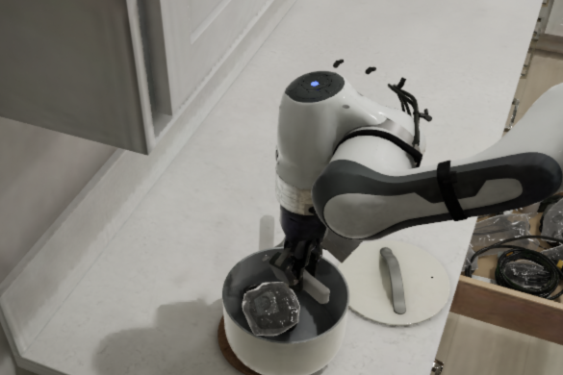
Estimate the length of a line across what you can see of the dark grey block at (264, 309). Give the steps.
Actual size ≈ 9.3 cm
Edges: (243, 311), (300, 306)
Size in pixels = √((300 − 243)² + (311 − 306)²) = 57 px
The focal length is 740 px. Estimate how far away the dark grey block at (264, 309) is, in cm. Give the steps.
Depth = focal length × actual size ÷ size in pixels = 740 × 9.3 ÷ 57 = 120.7 cm
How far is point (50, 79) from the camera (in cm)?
81.8
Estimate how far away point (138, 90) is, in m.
0.775
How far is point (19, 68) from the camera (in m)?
0.827
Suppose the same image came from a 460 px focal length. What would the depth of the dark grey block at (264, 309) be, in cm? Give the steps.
Depth = focal length × actual size ÷ size in pixels = 460 × 9.3 ÷ 57 = 75.1 cm
